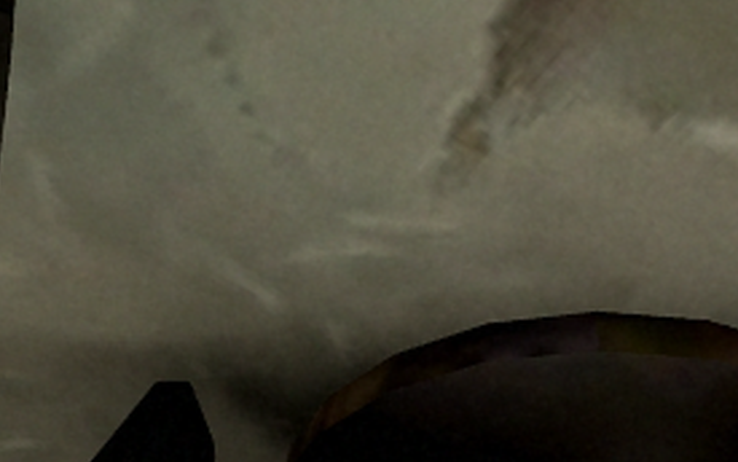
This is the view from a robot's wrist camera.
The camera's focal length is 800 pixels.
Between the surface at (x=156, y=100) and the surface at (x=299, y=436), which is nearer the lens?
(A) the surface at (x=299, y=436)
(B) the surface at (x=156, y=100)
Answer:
B
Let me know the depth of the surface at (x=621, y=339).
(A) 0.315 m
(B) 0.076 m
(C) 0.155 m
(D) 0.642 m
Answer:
B
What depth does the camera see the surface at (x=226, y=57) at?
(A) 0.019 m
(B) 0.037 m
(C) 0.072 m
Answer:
C
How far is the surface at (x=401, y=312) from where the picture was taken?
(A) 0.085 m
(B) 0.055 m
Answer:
A
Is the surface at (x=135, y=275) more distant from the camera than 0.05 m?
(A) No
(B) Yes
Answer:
B
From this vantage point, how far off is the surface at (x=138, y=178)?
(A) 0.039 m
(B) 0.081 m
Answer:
B
